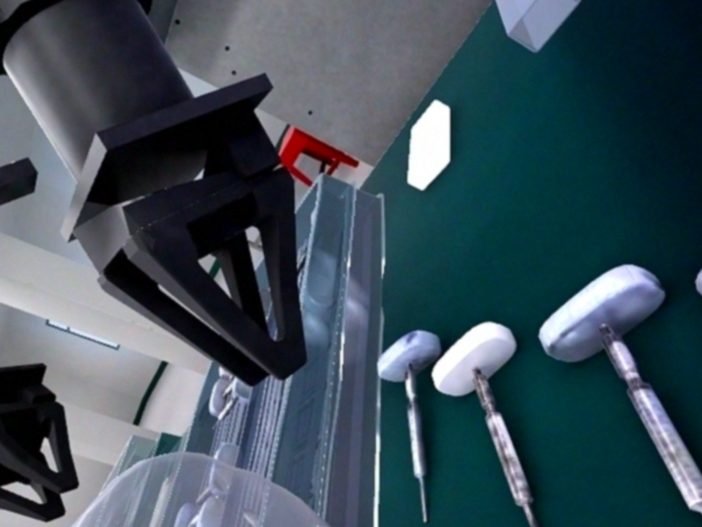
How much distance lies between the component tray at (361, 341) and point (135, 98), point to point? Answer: Somewhere around 18.5 centimetres.
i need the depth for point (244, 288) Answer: Around 23.4 centimetres.
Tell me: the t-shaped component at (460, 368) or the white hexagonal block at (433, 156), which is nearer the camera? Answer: Going with the t-shaped component.
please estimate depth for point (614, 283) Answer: Estimated at 15.6 centimetres.
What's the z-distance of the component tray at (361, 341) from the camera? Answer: Its depth is about 31.4 centimetres.
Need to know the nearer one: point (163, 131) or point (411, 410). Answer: Should be point (163, 131).
